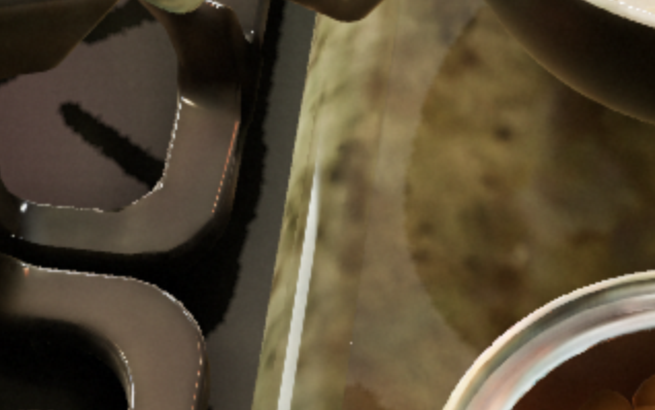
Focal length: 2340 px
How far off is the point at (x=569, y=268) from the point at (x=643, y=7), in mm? 54 mm
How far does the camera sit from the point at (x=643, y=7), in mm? 443 mm
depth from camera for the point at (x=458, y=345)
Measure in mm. 417 mm
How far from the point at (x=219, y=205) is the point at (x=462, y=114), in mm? 166 mm
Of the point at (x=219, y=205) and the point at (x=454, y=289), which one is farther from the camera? the point at (x=219, y=205)
